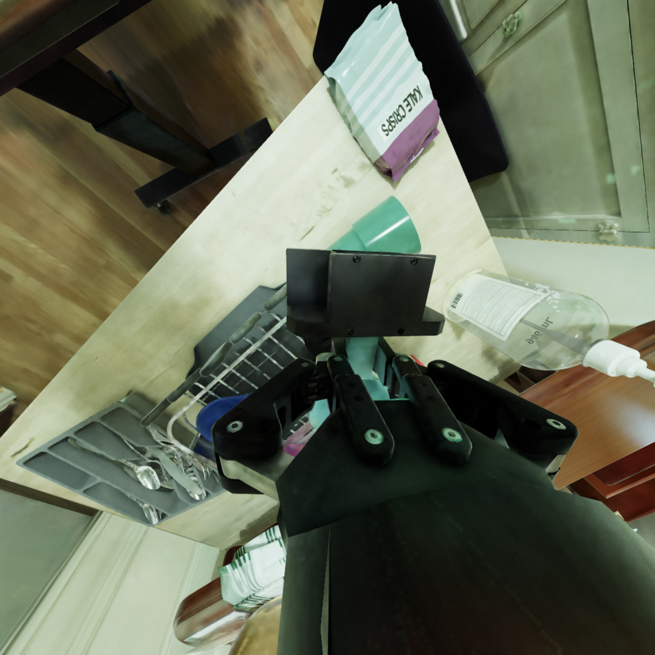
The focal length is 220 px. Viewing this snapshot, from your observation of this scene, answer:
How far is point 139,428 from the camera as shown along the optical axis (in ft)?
1.43

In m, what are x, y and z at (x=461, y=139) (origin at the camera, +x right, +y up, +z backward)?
(0.451, 0.634, -0.748)

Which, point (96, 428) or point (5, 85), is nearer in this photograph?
point (5, 85)

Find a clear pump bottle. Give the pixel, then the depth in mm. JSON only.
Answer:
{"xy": [562, 332], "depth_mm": 236}

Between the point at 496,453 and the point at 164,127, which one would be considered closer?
the point at 496,453

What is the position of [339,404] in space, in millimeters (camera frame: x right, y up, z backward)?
(5, -35, -100)

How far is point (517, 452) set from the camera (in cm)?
8.1

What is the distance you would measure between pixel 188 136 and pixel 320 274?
91.1cm

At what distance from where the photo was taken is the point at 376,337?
14.8cm

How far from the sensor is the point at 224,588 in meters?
0.48

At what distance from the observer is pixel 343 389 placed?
91 mm

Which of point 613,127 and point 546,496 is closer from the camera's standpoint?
point 546,496

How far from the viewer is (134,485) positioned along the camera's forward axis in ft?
1.60

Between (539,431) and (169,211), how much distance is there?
1.40 m

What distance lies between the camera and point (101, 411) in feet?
1.25

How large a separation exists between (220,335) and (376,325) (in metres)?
0.33

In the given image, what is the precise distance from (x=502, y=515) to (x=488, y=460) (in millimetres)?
46

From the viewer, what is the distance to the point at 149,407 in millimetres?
423
